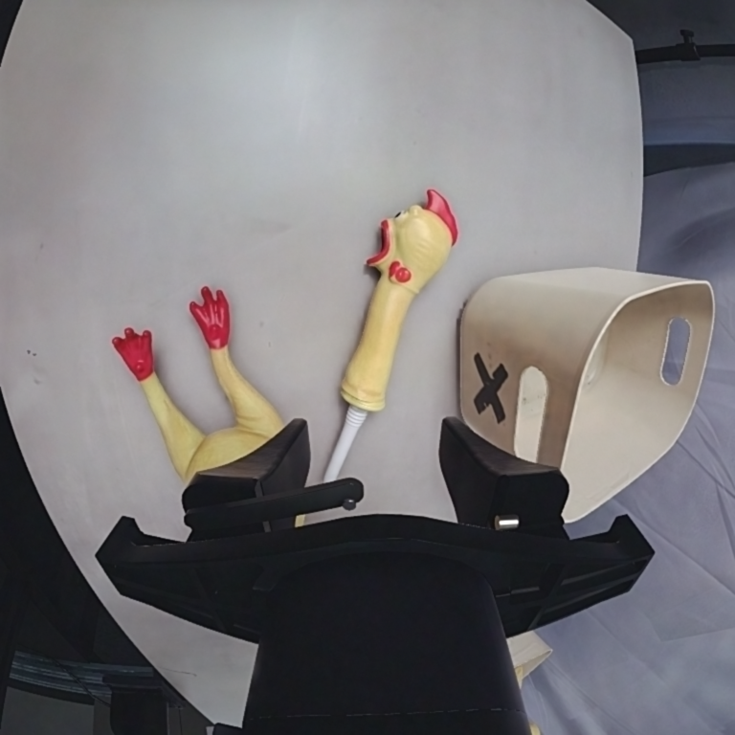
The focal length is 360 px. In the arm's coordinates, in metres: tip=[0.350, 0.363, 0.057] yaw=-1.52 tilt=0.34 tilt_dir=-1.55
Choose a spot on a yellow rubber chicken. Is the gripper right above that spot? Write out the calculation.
Yellow rubber chicken: at (218, 452)
Spot straight below the gripper: (316, 355)
Gap right in the picture ≈ -0.080 m
Gap up in the picture ≈ -0.042 m
Picture right, in the arm's axes = (cos(yaw), sin(yaw)) = (cos(-1.52), sin(-1.52)) = (0.051, -0.999)
Picture up, in the arm's axes = (-sin(yaw), cos(yaw)) = (0.999, 0.051)
Move = gap right × picture right + gap up × picture up = -0.080 × (0.051, -0.999) + (-0.042) × (0.999, 0.051) = (-0.046, 0.078) m
Goal = tip + move = (0.350, 0.363) + (-0.046, 0.078) = (0.304, 0.441) m
Length of the move = √((-0.046)² + 0.078²) = 0.091 m
Lined up (within 0.02 m)? 0.091 ≥ 0.02, so no
